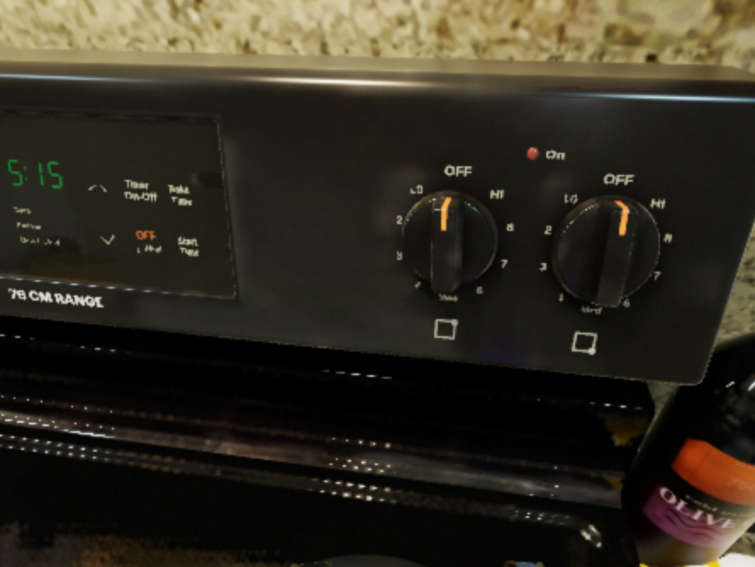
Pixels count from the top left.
The scene depth at the stove knob at (445, 252) is 205 millimeters.
A grasp on the stove knob at (445, 252) requires a jaw opening of about 44 millimeters.
